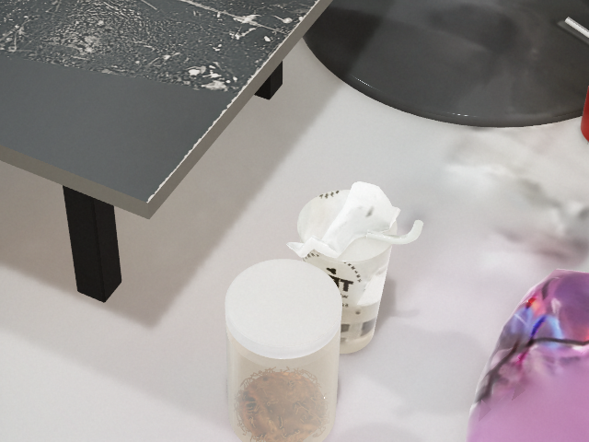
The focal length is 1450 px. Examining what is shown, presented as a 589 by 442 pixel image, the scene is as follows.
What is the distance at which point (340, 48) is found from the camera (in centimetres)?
151.3

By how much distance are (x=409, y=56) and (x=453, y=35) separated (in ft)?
0.168

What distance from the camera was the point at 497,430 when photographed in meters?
1.147

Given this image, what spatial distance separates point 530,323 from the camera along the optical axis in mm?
1223

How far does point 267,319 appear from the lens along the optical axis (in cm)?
108.7

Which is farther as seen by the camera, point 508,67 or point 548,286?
point 508,67

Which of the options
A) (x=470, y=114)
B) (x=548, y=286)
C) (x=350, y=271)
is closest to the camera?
(x=350, y=271)

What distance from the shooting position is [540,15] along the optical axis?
59.62 inches

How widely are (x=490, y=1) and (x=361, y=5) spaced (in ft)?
0.449

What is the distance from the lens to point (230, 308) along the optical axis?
109.4 cm

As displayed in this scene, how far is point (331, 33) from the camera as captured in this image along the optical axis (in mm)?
1527

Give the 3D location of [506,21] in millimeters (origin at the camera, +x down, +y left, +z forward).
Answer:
(-207, -220, 1505)

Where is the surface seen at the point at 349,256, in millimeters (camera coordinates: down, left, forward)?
(28, -43, 1148)

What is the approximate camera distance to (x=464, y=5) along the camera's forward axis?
4.983 feet

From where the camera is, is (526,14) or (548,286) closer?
(548,286)

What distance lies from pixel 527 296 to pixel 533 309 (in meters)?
0.025

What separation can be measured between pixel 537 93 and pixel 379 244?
0.383 m

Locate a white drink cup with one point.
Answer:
(341, 243)
